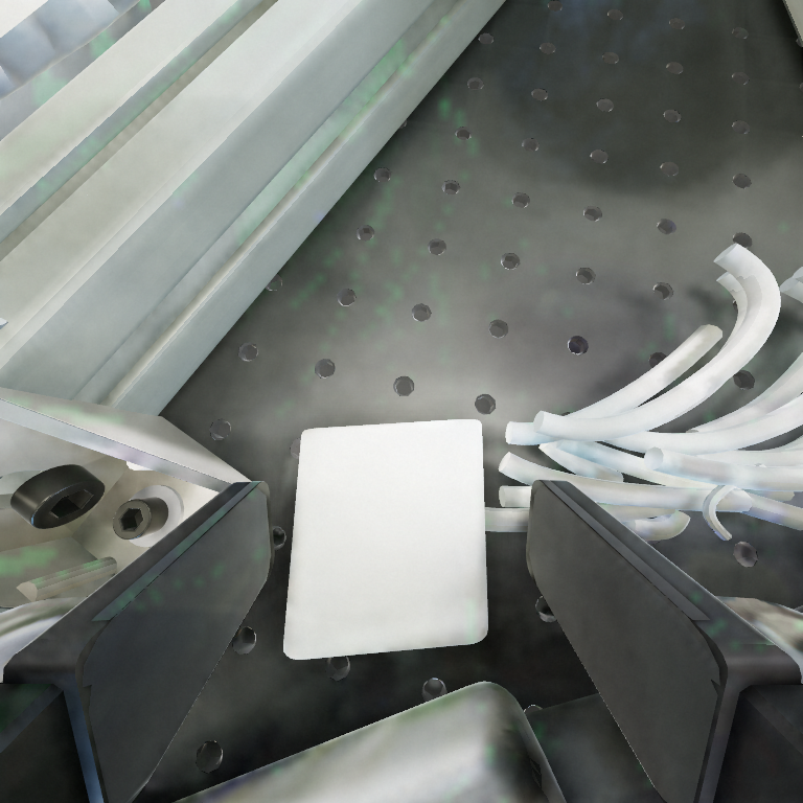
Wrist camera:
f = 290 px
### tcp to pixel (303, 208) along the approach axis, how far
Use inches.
1.4 in

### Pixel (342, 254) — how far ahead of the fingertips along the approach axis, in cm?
4.4 cm

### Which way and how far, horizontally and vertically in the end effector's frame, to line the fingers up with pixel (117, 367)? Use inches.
2.9 in left; 1.3 in up

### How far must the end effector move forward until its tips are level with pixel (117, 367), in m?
0.015 m

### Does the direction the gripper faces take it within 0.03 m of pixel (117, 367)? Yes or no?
no

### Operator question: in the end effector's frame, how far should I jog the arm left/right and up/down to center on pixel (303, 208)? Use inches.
1.2 in left; 3.2 in up

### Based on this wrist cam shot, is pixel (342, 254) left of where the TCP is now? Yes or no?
yes

